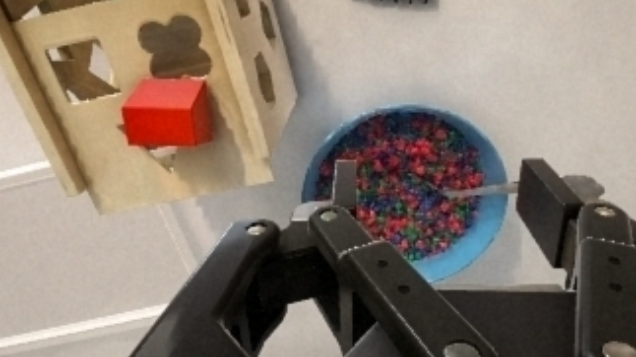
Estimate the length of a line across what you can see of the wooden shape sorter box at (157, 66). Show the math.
Actual size ~ 18.6 cm
Edge pixels: (17, 101), (281, 37)
Size in the image = sqrt((281 - 17)**2 + (101 - 37)**2) = 272 px
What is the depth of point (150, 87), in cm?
28.0
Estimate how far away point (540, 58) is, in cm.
41.6
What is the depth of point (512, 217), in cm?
48.1
